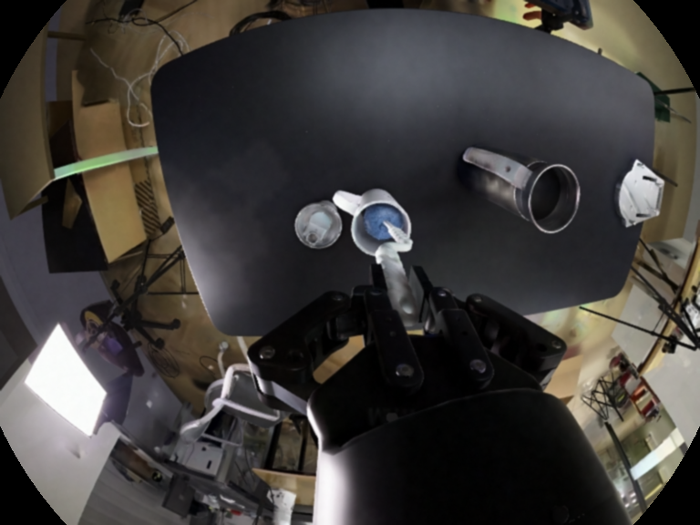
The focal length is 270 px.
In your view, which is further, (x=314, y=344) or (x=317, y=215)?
(x=317, y=215)

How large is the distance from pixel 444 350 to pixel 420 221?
42.9 centimetres

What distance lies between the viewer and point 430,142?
42.6cm

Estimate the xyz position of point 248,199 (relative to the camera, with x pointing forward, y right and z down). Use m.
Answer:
(0.484, -0.198, -0.124)

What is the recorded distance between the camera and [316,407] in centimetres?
6.9

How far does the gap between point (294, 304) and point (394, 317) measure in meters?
0.518

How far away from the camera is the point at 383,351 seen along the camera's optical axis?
8.5 cm

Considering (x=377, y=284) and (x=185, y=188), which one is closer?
(x=377, y=284)

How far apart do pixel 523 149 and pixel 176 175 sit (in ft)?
2.333

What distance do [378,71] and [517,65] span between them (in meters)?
0.276

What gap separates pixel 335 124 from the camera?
419 millimetres

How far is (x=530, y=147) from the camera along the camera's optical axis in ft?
1.345

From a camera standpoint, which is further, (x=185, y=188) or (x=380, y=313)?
(x=185, y=188)

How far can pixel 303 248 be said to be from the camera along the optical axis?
1.736ft

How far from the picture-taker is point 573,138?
386 millimetres

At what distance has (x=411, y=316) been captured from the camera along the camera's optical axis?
136 mm

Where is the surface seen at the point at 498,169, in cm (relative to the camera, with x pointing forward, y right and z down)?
(25.9, 16.9, -10.5)
